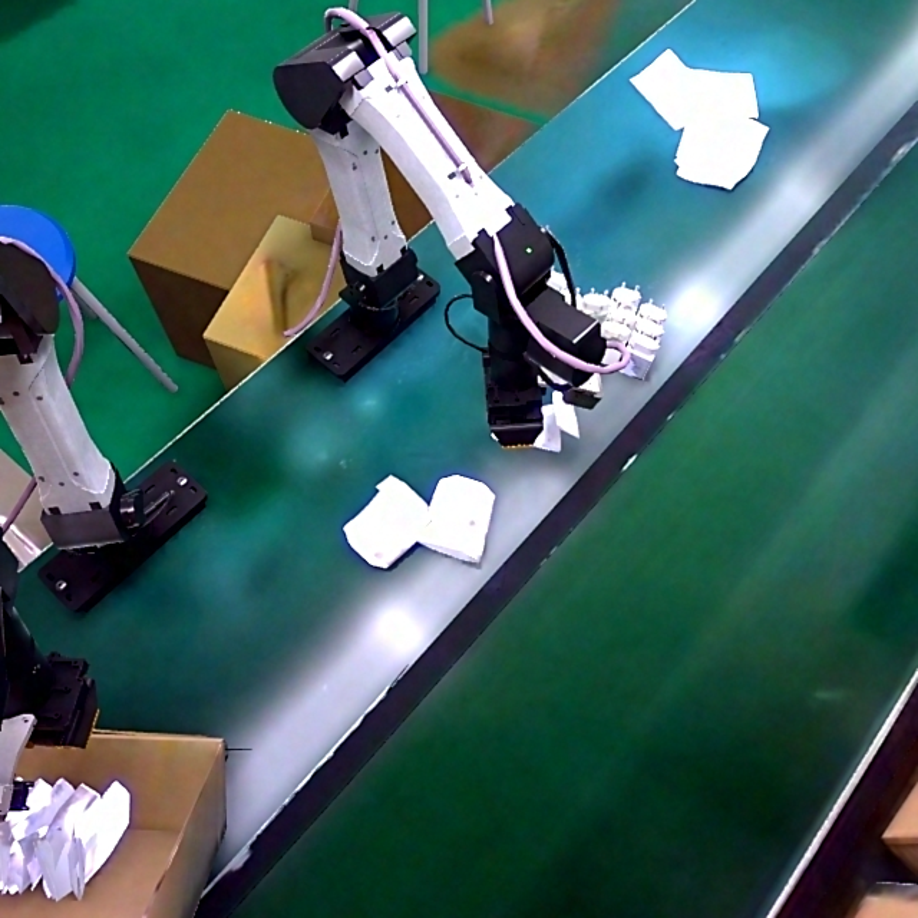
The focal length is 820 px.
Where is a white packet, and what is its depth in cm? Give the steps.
Pixel: (376, 542)
Edges: (358, 551), (415, 494)
Size in pixels = sqrt((415 - 358)^2 + (551 - 494)^2) = 81 px
Physical size: about 9.9 cm
Distance = focal length * physical size / size in pixels = 820 * 9.9 / 81 = 100.2 cm
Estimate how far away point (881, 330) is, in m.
1.173
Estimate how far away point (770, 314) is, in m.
1.176
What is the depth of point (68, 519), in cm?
82.0
